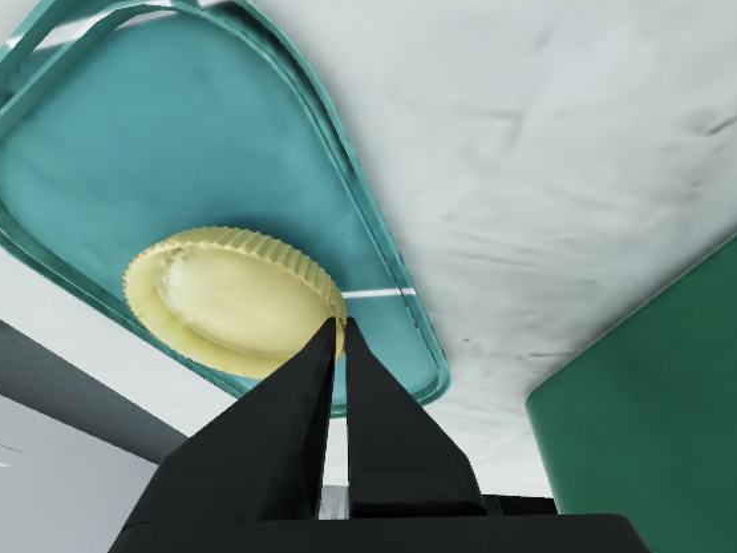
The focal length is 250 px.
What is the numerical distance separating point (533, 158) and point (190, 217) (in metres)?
0.138

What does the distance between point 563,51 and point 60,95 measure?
0.517 feet

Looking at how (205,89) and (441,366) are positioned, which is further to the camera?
(441,366)

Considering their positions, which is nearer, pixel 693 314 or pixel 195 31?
pixel 195 31

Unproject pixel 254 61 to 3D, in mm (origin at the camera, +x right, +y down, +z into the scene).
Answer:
(-34, -64, 70)

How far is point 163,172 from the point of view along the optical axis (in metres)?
0.094

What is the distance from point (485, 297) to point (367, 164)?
0.298 ft

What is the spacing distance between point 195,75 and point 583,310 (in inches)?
7.67

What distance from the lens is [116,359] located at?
201 mm

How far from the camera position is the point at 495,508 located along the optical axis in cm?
70.4

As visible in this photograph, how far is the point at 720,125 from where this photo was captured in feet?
0.259

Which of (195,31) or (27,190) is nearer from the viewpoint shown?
(195,31)

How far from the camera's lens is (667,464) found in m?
0.107

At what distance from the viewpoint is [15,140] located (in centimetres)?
8.8

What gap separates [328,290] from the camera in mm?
95

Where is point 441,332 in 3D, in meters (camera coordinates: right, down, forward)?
(0.044, 0.033, 0.156)

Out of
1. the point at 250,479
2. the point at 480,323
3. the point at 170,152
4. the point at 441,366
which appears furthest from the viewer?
the point at 441,366

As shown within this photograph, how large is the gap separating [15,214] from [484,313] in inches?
9.21

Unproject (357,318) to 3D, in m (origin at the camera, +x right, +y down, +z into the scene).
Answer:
(-0.007, 0.023, 0.147)

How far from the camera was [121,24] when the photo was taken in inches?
2.59

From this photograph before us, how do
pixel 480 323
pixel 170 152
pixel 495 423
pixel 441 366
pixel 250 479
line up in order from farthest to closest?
pixel 495 423 > pixel 441 366 > pixel 480 323 > pixel 170 152 > pixel 250 479

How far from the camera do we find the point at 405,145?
0.086 metres

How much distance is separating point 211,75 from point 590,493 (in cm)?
24.0
